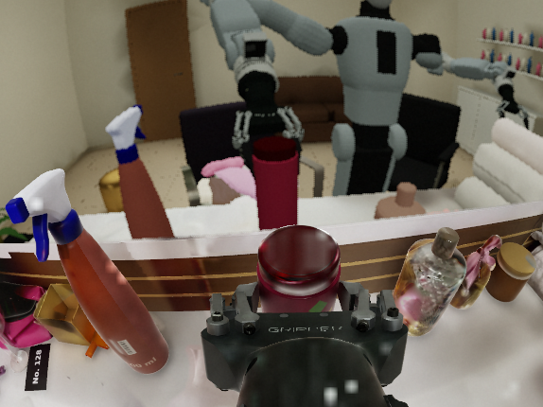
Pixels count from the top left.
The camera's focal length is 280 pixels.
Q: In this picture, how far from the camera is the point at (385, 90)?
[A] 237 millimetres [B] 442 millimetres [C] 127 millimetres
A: A
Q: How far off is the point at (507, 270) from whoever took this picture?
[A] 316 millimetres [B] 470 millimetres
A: A
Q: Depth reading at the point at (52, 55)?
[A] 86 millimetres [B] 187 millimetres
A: B
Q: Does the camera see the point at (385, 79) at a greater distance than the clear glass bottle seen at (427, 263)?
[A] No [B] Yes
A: A
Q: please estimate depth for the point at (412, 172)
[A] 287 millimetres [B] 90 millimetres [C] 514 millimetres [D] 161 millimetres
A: A
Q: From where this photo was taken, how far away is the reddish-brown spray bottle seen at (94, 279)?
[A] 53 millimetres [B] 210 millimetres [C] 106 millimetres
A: B
